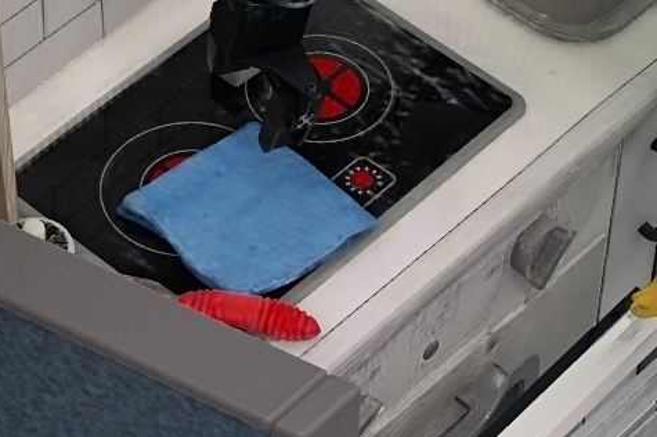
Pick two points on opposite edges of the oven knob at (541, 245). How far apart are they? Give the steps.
Physical size ≈ 4.0 cm
Opposite edges: (524, 277), (555, 220)
Apparent size = sqrt((555 - 524)^2 + (277 - 220)^2) = 65 px
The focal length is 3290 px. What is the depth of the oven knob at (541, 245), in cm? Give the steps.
Distance from the camera = focal length * physical size / apparent size = 3290 * 4.0 / 65 = 202.5 cm
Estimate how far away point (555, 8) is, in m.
2.162
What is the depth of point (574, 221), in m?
2.061
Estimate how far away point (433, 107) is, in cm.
201.0
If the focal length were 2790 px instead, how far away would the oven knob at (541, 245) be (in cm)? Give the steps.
Distance from the camera = focal length * physical size / apparent size = 2790 * 4.0 / 65 = 171.7 cm
